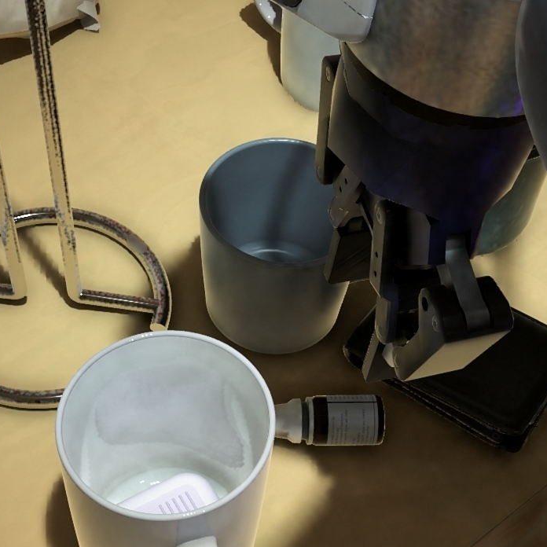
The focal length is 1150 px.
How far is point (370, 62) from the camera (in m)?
0.343
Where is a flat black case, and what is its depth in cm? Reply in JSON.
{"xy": [501, 392], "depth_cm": 60.3}
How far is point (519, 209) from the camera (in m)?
0.674
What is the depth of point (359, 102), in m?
0.370
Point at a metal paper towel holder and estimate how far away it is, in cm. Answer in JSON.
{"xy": [45, 86], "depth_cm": 50.4}
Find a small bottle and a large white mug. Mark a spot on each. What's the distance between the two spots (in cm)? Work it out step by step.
Small bottle: pixel (335, 410), depth ~ 59.2 cm
Large white mug: pixel (204, 431), depth ~ 54.7 cm
Offset across the image ~ 6.2 cm
Depth offset = 59.2 - 54.7 = 4.5 cm
Distance = sqrt(offset across the image**2 + depth offset**2) = sqrt(6.2**2 + 4.5**2) = 7.7 cm
